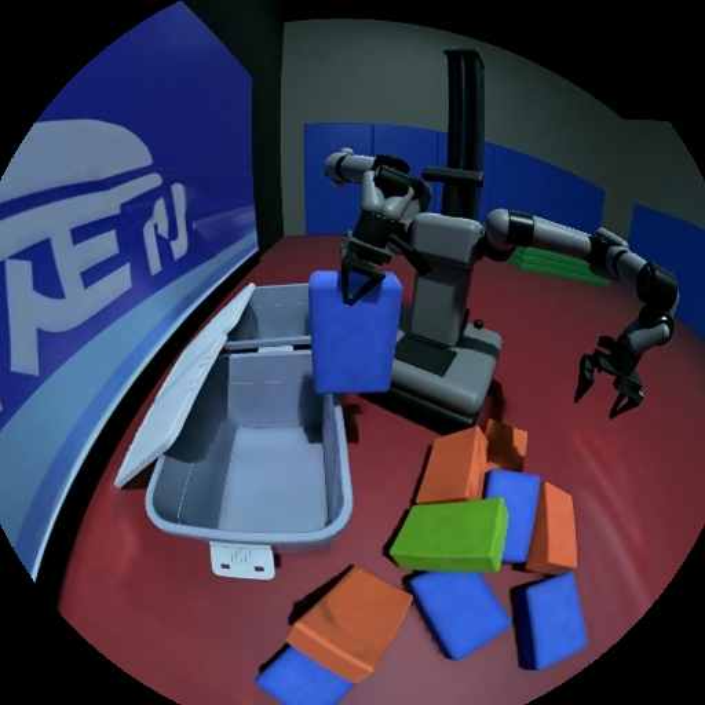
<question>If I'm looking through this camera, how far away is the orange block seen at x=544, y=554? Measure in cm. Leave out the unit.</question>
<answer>36.8</answer>
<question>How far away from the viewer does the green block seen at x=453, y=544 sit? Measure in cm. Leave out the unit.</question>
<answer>39.6</answer>
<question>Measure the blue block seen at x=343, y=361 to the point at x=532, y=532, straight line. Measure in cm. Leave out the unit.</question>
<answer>61.4</answer>
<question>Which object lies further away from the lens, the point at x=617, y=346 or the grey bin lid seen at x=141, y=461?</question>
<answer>grey bin lid seen at x=141, y=461</answer>
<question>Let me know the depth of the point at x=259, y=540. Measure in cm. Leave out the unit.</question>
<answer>31.5</answer>
